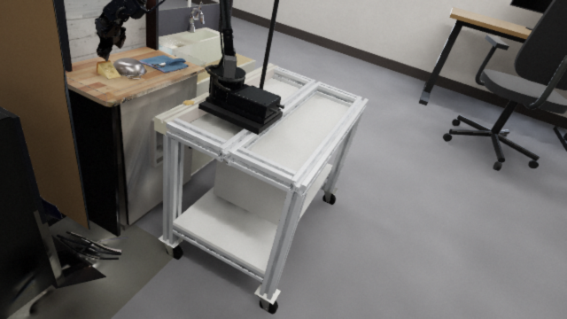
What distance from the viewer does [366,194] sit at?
5.235ft

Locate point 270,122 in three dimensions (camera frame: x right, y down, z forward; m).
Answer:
(-0.035, -0.100, 0.905)

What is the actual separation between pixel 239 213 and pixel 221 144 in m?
0.355

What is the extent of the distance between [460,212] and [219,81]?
4.488 ft

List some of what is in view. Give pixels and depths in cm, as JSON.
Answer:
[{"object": "yellow cheese wedge", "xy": [106, 73], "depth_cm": 91.2}, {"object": "blue towel", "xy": [158, 60], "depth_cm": 107.2}, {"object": "silver metal pan", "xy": [130, 64], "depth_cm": 95.5}]

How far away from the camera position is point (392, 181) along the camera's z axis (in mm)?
1739

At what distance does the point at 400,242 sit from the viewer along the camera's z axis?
1.372m

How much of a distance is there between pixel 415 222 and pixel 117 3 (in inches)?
54.29

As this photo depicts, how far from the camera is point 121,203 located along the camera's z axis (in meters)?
1.202

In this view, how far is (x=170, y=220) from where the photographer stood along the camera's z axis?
992 millimetres

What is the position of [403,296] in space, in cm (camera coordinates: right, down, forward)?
(41.6, 47.4, 115.4)

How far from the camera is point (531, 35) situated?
1.738 meters

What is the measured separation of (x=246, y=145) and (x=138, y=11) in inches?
15.45

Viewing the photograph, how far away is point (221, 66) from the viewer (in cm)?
91.5

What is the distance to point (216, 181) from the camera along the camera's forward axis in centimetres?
108.9

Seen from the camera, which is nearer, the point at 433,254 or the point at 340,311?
the point at 340,311

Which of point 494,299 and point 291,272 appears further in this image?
point 494,299

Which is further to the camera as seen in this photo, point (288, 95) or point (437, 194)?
point (437, 194)
